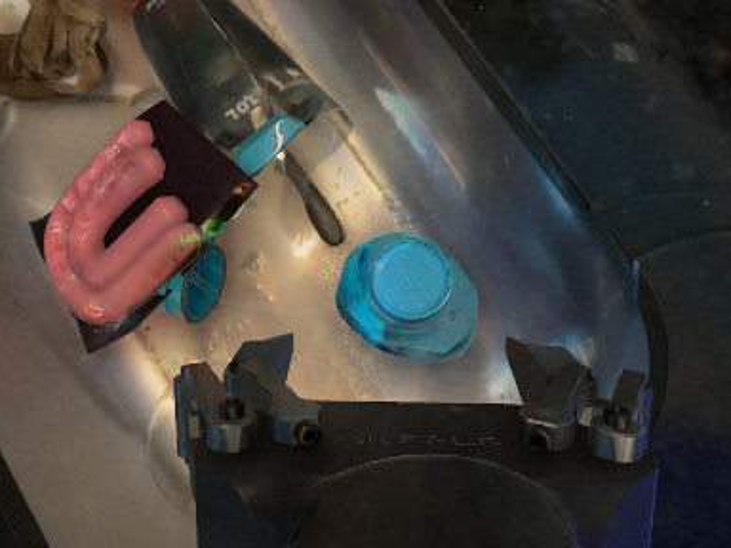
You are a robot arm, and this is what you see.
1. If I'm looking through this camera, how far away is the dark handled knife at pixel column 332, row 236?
Looks like 17.7 in.
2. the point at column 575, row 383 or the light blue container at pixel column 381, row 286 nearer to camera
Pretty sure it's the point at column 575, row 383.
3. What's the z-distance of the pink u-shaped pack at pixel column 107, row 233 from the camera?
Estimated at 16.6 in.
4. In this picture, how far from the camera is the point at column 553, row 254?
I'd estimate 15.3 in.
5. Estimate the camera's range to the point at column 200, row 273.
The camera is 17.3 in from the point at column 200, row 273.
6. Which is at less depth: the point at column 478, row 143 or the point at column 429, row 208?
The point at column 478, row 143 is the nearer one.
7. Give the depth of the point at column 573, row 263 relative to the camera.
14.7 in, roughly.
